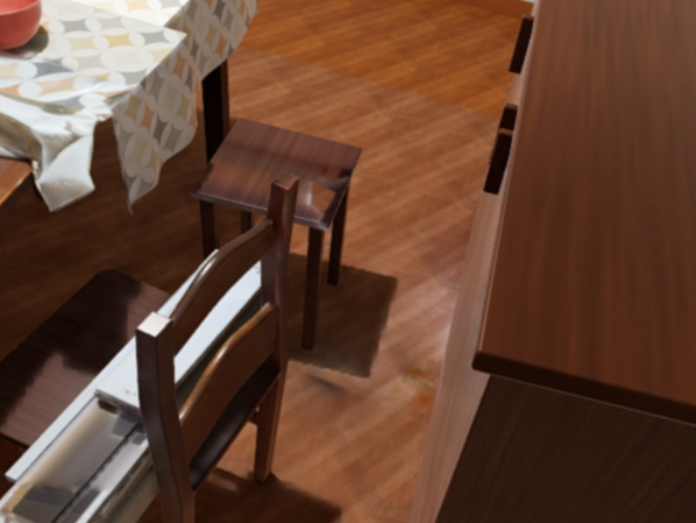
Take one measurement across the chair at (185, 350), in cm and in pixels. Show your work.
Actual size ≈ 46.1 cm
Edge pixels: (88, 280), (279, 418)
Size in pixels = √((279 - 88)² + (418 - 280)²) = 236 px
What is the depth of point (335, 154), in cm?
187.5
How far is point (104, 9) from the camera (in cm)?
154.5
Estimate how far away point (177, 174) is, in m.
2.442
